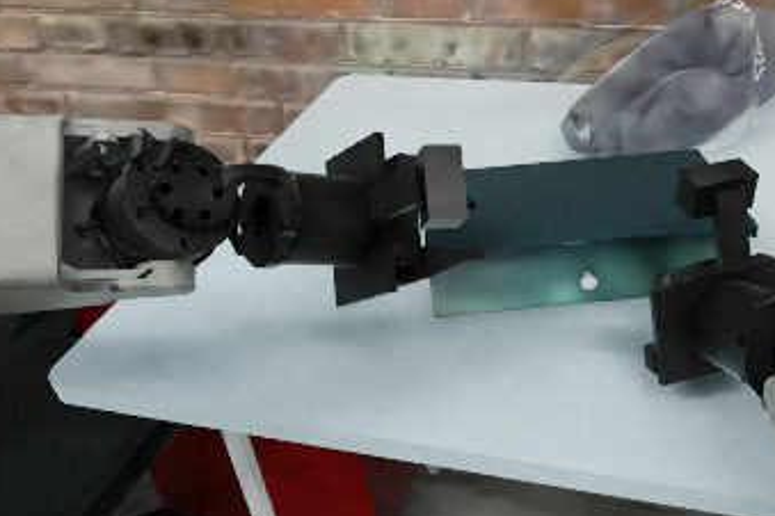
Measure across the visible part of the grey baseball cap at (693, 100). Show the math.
Real size ≈ 14.4 cm
Opposite edges: (649, 39), (729, 148)
Size in pixels = sqrt((729 - 649)^2 + (148 - 39)^2) = 135 px
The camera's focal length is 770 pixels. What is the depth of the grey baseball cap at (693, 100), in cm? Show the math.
Distance = focal length * real size / size in pixels = 770 * 14.4 / 135 = 82.1 cm
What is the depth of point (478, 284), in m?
0.589
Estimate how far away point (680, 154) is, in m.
0.666
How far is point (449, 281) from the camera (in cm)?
58.6
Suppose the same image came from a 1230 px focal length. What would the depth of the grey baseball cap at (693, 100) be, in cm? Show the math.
Distance = focal length * real size / size in pixels = 1230 * 14.4 / 135 = 131.2 cm
